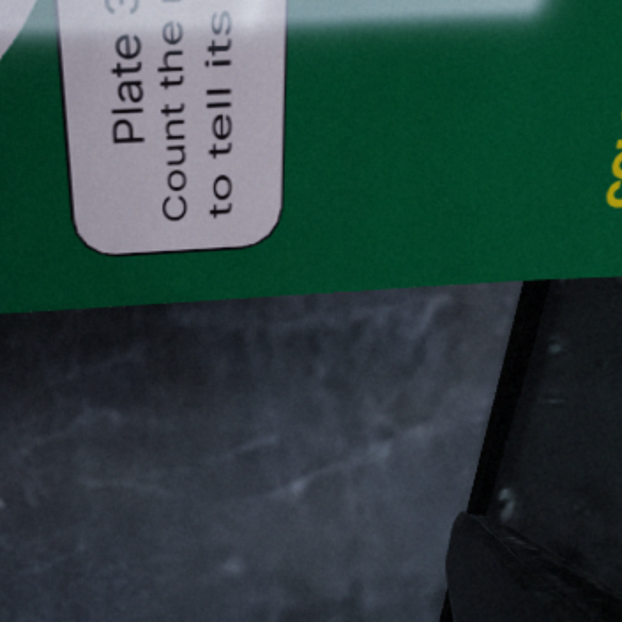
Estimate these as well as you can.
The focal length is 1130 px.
[INFO] the point at (x=280, y=151) offset from the gripper tips along pointing direction: 0.8 centimeters
[INFO] TCP lateral offset to the point at (x=280, y=151): right 1.2 centimeters
